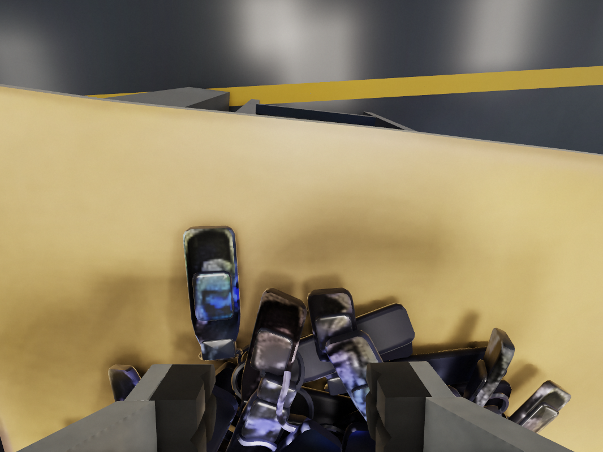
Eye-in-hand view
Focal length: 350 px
What's the horizontal offset of pixel <236, 375> from the tool tip in this view? Tell me briefly.
=> 2.6 centimeters to the left.
In gripper terms, how much left/right and up/down until the tool tip points at pixel <213, 182>? Answer in a sentence.
=> Correction is 3.2 centimeters to the left and 5.3 centimeters up.
How far sideways must you move the gripper to be aligned with pixel <361, 380>? Tell me briefly.
=> Estimate: 3.1 centimeters to the right.
Forward gap along the gripper's pointing direction between gripper tips and pixel <213, 182>? Tell me briefly.
=> Something like 6.2 centimeters.
